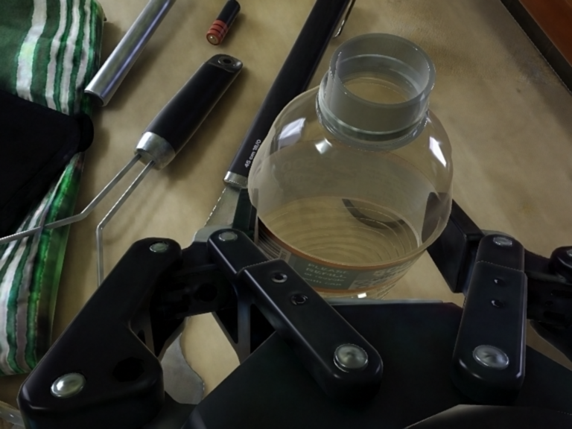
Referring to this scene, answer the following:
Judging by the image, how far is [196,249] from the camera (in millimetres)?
129

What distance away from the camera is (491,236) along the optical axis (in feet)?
0.429

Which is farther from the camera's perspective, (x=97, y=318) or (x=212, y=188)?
(x=212, y=188)

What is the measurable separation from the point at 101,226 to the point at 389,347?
0.246 m

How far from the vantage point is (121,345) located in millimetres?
85

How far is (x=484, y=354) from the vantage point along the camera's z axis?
8.0cm

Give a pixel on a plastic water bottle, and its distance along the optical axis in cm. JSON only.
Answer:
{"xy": [362, 178], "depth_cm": 11.7}

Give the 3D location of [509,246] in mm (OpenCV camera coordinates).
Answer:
(64, 9, 126)

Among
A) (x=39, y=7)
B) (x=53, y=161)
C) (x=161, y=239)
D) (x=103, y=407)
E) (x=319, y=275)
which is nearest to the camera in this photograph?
(x=103, y=407)

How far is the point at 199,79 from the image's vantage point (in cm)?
35.0

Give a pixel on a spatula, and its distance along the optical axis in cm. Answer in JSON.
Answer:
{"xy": [107, 80], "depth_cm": 35.7}

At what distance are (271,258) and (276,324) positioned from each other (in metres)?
0.080

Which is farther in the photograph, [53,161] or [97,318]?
[53,161]

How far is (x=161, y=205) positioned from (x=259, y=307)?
0.247m

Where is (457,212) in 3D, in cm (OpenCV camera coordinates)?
(5.9, -0.1, 15.0)

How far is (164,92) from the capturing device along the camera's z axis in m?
0.378

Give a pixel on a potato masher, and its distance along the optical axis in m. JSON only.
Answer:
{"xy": [214, 83], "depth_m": 0.355}

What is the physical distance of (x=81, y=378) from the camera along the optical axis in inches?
3.03

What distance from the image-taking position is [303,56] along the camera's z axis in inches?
14.26

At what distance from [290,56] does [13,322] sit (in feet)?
0.896
